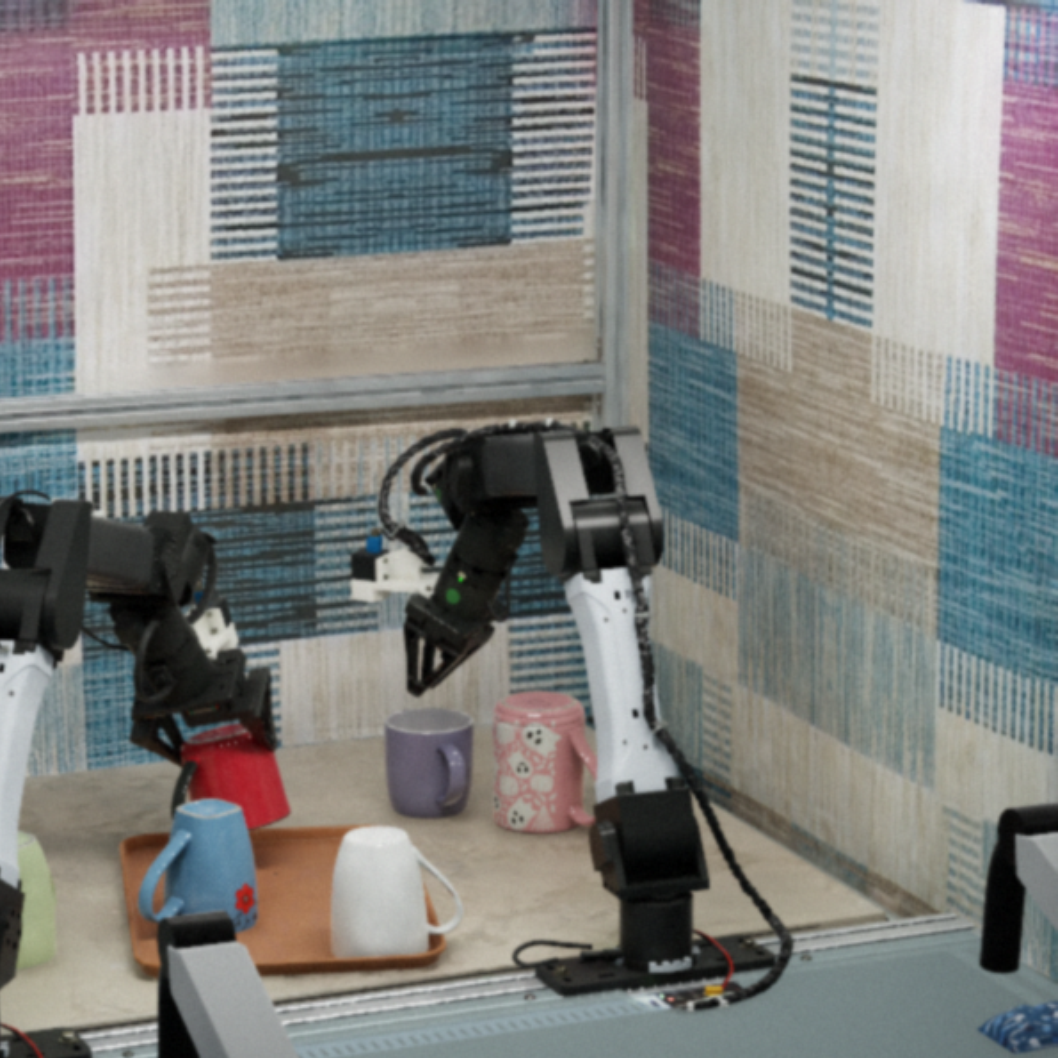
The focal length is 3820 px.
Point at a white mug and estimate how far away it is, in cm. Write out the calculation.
Location: (383, 861)
Opposite edges: (396, 828), (396, 954)
Apparent size = 954 - 828 = 126 px
Actual size ~ 10.9 cm
Depth = focal length * actual size / apparent size = 3820 * 10.9 / 126 = 330.5 cm
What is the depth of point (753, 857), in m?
3.54
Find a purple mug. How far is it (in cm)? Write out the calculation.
Location: (422, 786)
Opposite edges: (384, 763), (472, 763)
Apparent size = 472 - 384 = 88 px
Actual size ~ 8.5 cm
Depth = focal length * actual size / apparent size = 3820 * 8.5 / 88 = 369.0 cm
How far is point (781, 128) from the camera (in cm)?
351.5
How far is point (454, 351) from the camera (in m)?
3.90
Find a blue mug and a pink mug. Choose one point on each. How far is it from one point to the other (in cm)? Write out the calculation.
Blue mug: at (208, 872), depth ~ 331.2 cm
Pink mug: at (539, 728), depth ~ 358.4 cm
Offset in the image plane ~ 32.3 cm
Depth offset = 358.4 - 331.2 = 27.2 cm
Total distance = sqrt(offset in the image plane**2 + depth offset**2) = sqrt(32.3**2 + 27.2**2) = 42.2 cm
